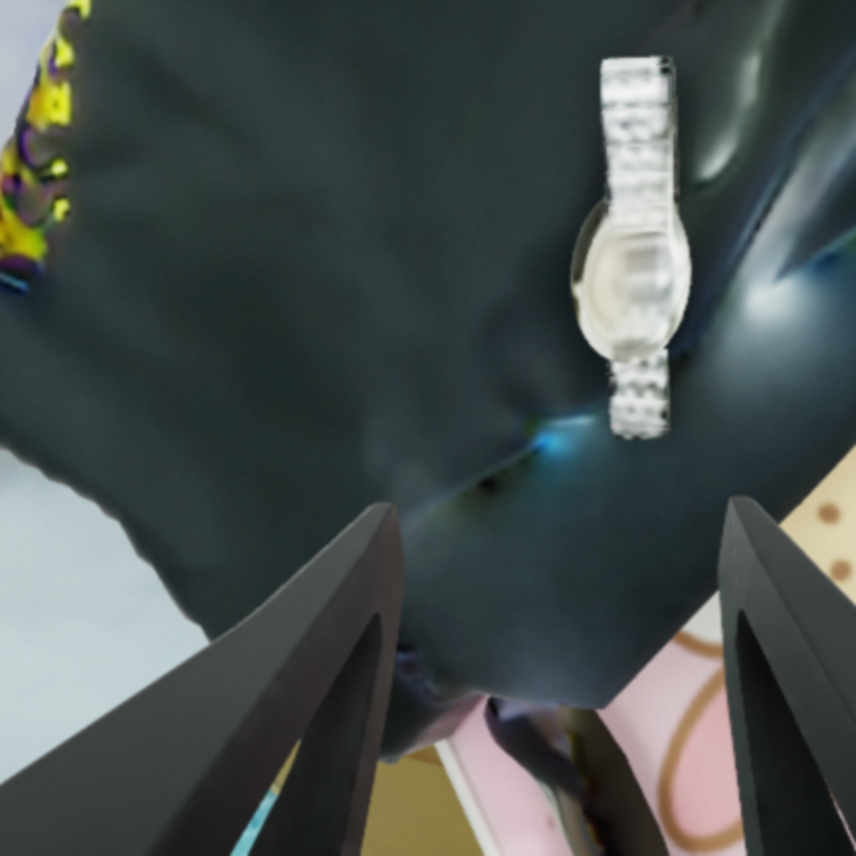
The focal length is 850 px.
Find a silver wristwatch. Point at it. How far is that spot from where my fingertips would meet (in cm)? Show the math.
Where the fingertips would meet: at (559, 532), depth ≈ 11.9 cm
Silver wristwatch: at (623, 230), depth ≈ 17.1 cm
Ahead = object depth − fingertip depth = 17.1 − 11.9 = 5.2 cm
Right of the fingertips ≈ 1.4 cm
Down from the fingertips ≈ -5.4 cm
Straight-line distance = √(ahead² + right² + down²) = √(5.2² + 1.4² + (-5.4)²) = 7.6 cm
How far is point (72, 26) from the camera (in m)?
0.165
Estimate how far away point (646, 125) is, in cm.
16.1
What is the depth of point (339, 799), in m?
0.100
